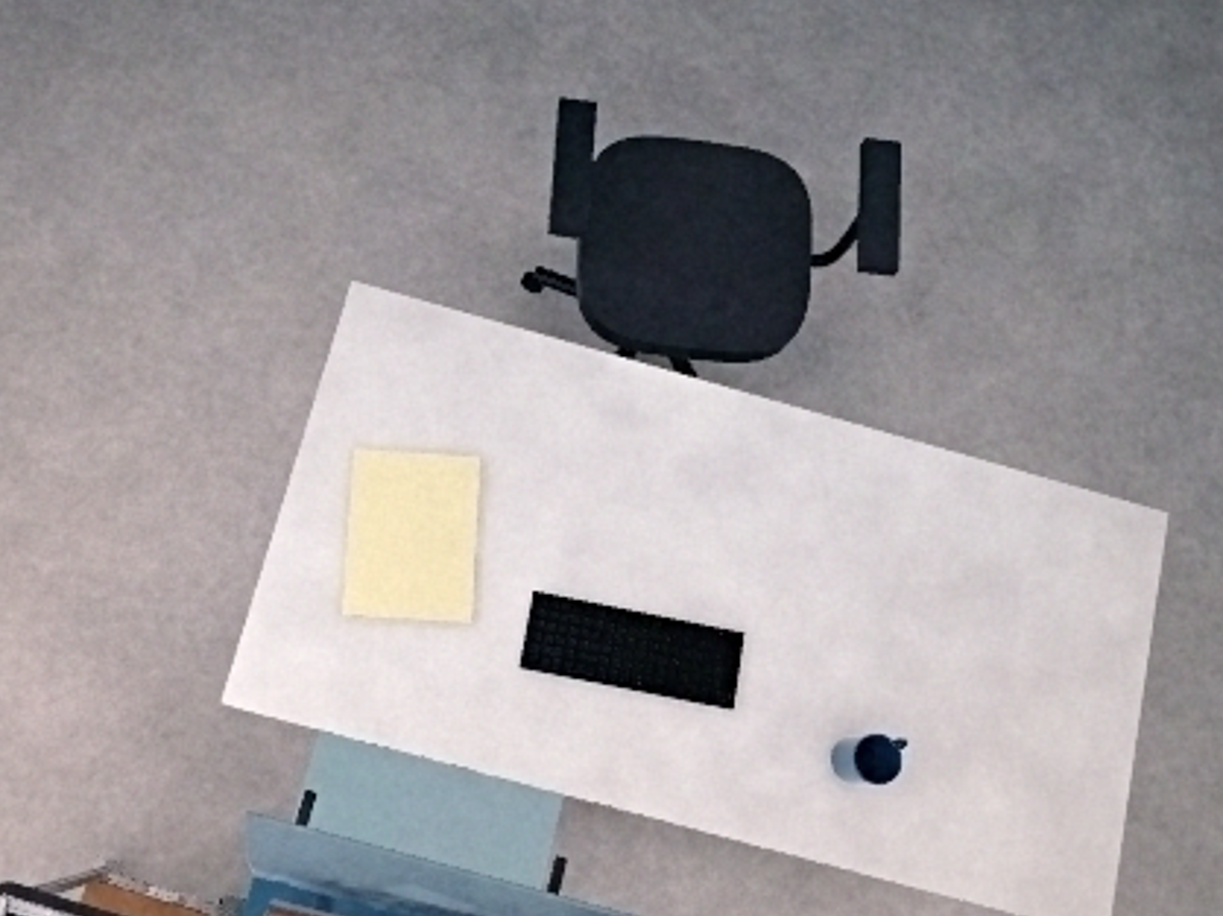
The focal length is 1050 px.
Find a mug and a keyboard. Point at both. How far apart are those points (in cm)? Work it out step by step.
Mug: at (876, 762), depth ≈ 172.7 cm
Keyboard: at (639, 642), depth ≈ 171.6 cm
Offset in the image plane ≈ 44.0 cm
Depth offset = 172.7 - 171.6 = 1.1 cm
Distance = sqrt(offset in the image plane^2 + depth offset^2) = sqrt(44.0^2 + 1.1^2) = 44.0 cm
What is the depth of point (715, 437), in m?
1.809
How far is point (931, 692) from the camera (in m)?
1.767
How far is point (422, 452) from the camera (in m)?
1.757
